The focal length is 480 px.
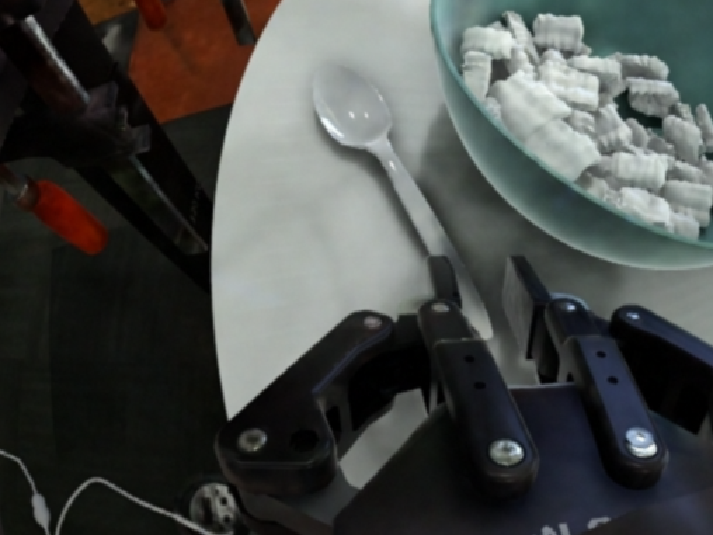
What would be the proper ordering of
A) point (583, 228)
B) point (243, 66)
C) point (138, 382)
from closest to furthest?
1. point (583, 228)
2. point (138, 382)
3. point (243, 66)

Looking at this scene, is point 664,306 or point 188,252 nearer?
point 664,306

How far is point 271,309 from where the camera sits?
18.4cm

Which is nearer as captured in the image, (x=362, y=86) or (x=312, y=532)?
(x=312, y=532)

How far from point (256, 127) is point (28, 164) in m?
1.383

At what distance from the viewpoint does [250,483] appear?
0.262ft

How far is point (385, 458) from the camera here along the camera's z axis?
160 millimetres

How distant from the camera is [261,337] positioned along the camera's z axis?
18.0cm

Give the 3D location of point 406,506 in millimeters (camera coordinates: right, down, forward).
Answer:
(8, 39, 71)

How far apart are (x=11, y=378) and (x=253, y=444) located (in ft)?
4.067

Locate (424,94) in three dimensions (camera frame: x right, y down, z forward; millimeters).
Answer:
(31, -84, 218)

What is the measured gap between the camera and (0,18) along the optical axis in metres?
0.122

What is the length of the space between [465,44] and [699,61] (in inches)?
5.17

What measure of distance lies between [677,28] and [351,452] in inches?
10.10

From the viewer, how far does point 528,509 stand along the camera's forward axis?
6.6 cm

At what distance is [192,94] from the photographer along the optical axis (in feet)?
3.969

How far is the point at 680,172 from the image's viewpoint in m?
0.171
